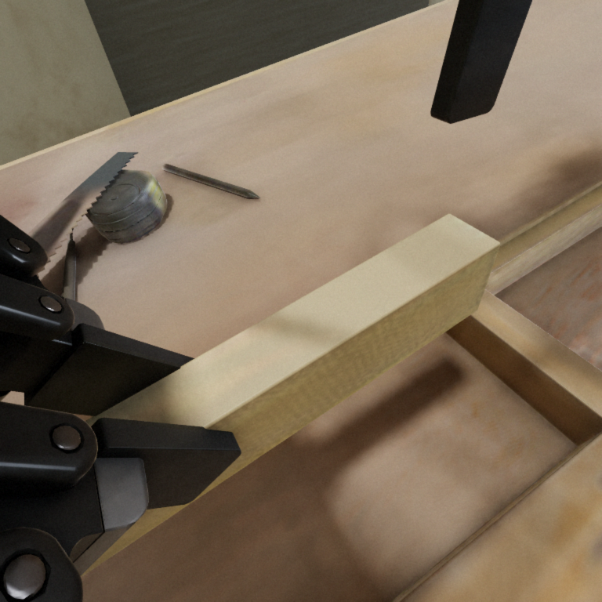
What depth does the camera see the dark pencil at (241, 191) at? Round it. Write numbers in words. Thirteen inches
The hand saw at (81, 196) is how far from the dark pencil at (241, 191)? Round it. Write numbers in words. Five inches
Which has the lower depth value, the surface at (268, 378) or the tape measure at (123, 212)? The surface at (268, 378)
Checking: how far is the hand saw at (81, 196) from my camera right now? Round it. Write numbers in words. Twelve inches
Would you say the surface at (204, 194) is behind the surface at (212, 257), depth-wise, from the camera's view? Yes
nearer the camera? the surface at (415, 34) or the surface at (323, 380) The surface at (323, 380)
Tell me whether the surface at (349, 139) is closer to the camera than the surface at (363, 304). No
